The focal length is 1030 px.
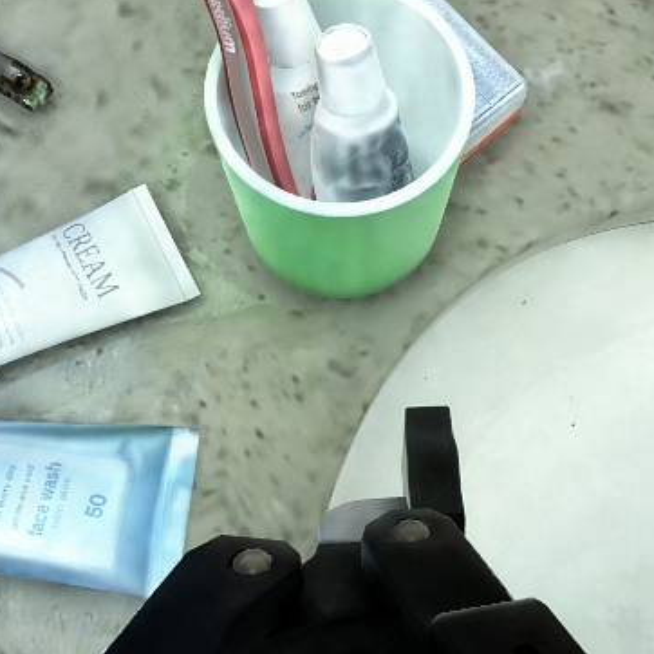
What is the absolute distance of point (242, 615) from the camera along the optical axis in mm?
109

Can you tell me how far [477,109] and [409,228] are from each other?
0.226ft

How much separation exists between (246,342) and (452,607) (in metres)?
0.251

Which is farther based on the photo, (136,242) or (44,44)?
(44,44)

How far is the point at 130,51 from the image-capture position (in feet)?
1.273

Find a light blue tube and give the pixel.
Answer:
(116,537)

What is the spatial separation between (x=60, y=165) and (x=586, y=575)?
28.0cm

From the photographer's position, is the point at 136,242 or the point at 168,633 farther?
the point at 136,242

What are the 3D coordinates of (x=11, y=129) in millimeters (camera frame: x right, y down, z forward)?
(-115, -73, 380)

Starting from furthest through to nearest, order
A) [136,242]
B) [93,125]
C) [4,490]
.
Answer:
[93,125] → [136,242] → [4,490]

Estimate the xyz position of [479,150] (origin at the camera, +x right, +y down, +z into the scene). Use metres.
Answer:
(0.056, -0.065, 0.373)

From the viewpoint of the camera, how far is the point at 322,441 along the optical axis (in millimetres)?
344

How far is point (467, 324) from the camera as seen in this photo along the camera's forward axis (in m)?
0.405

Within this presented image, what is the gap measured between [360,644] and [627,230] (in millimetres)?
311

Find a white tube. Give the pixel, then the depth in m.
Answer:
(46,298), 0.337 m

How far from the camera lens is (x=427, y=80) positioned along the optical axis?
316mm

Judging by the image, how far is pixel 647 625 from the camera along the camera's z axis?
17.68 inches

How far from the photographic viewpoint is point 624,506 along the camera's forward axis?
0.453 m

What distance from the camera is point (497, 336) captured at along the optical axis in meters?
0.417
